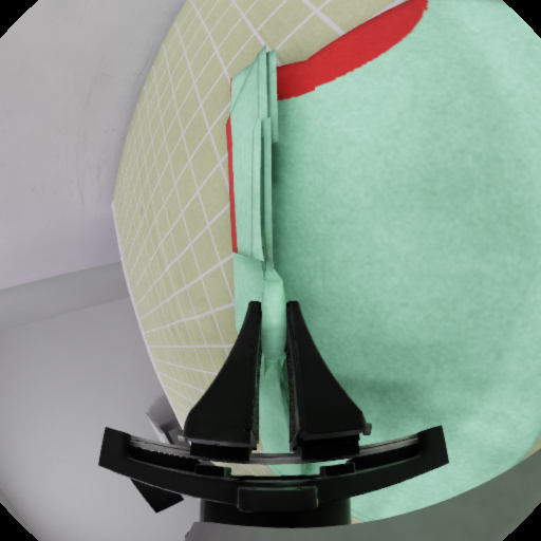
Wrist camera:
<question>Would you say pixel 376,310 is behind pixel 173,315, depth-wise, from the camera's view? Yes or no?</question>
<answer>No</answer>
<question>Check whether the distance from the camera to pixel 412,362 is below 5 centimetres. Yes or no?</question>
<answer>No</answer>
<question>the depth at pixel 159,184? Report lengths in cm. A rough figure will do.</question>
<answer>31 centimetres</answer>
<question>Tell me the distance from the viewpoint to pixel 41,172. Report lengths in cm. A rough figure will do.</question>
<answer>36 centimetres</answer>
